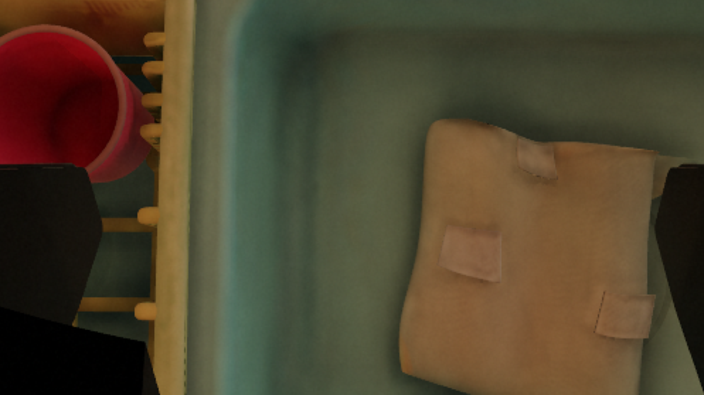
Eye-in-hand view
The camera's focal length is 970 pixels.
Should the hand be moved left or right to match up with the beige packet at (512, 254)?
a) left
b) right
b
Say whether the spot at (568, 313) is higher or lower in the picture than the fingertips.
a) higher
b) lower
b
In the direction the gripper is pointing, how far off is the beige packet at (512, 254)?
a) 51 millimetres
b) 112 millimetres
b
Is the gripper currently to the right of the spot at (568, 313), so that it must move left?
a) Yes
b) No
b
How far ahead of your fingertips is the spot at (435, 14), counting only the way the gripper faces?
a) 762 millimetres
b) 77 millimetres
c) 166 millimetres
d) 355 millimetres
c
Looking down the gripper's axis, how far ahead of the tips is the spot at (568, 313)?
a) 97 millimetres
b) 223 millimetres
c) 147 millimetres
a
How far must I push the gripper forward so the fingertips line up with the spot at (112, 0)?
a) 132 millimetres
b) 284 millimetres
a
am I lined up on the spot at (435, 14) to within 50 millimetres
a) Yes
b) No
b
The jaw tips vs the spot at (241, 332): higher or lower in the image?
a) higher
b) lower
a
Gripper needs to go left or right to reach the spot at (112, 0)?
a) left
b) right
a
